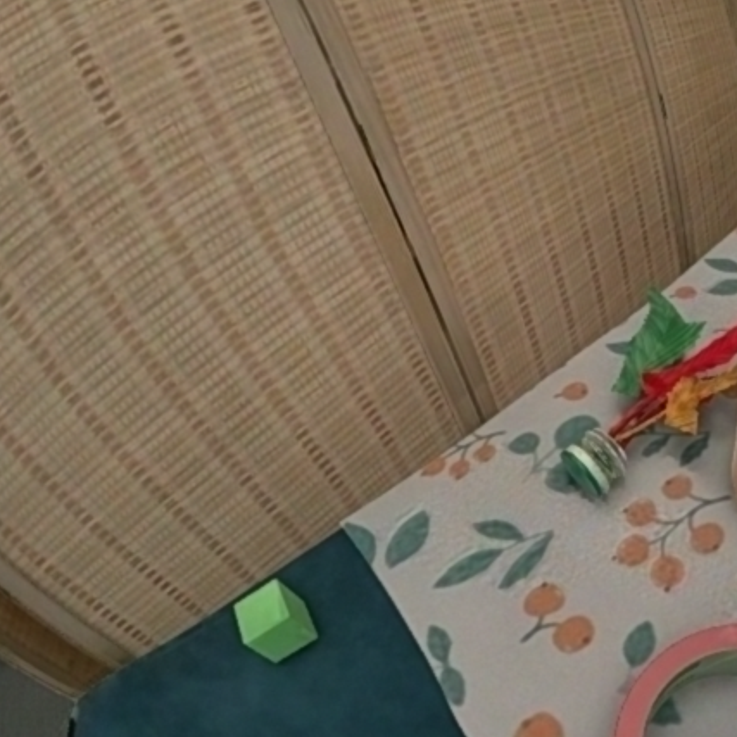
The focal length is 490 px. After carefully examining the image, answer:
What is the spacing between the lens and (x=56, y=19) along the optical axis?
0.242m

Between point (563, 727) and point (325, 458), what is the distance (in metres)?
0.323

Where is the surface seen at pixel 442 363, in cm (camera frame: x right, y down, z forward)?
(7.6, -0.5, 49.8)

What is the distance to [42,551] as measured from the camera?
1.128 feet

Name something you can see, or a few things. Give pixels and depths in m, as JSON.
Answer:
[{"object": "colourful decoration", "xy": [651, 356], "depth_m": 0.311}, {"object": "green cube", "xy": [273, 620], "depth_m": 0.280}]

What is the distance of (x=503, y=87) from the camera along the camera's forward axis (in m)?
0.434

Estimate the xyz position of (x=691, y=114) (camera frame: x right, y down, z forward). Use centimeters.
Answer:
(52.1, -43.5, 61.4)

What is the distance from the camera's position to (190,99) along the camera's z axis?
313 mm

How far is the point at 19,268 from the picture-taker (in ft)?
0.950

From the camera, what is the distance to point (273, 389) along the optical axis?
16.45 inches

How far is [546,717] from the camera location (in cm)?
19.5

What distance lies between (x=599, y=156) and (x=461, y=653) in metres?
0.570

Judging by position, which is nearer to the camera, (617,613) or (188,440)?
(617,613)

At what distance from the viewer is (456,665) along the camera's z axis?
24.3 cm

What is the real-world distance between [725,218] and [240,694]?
41.97 inches

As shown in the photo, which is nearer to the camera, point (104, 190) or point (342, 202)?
point (104, 190)

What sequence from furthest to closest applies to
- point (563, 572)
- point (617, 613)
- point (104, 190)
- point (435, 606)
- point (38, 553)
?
point (38, 553) > point (104, 190) > point (435, 606) > point (563, 572) > point (617, 613)
